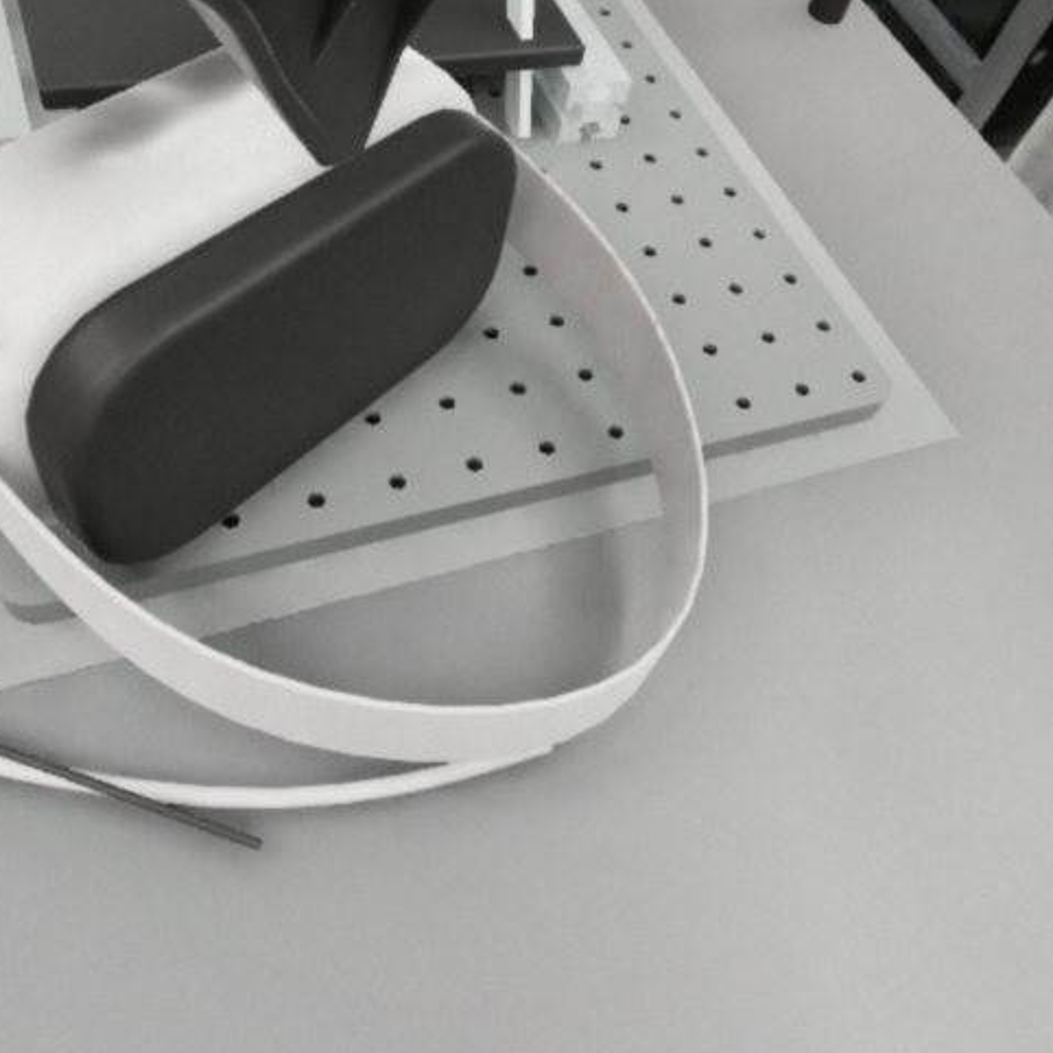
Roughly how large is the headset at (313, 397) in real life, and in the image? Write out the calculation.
Actual size ≈ 19.4 cm
Edge pixels: (75, 113), (590, 727)
Apparent size = √((590 - 75)² + (727 - 113)²) = 801 px
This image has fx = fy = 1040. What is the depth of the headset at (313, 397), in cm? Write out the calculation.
Distance from the camera = focal length · actual size / apparent size = 1040 · 19.4 / 801 = 25.2 cm
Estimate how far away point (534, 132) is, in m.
0.430
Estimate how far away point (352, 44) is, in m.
0.198
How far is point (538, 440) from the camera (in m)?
0.339
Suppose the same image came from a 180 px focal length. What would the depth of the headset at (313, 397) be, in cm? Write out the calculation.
Distance from the camera = focal length · actual size / apparent size = 180 · 19.4 / 801 = 4.4 cm
